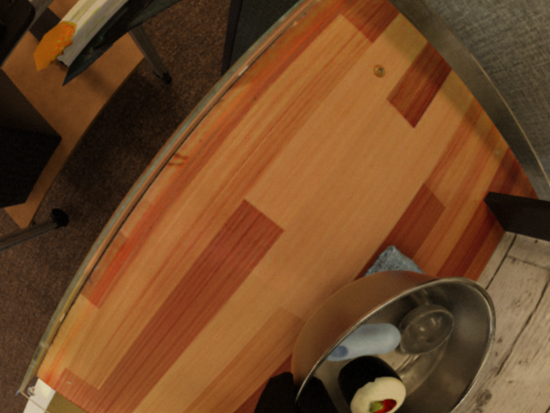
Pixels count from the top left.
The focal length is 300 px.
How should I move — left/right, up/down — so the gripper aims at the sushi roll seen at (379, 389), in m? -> 0.043 right and 0.009 down
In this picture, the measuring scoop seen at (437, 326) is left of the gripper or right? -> right
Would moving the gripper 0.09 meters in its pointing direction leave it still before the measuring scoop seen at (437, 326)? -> No.
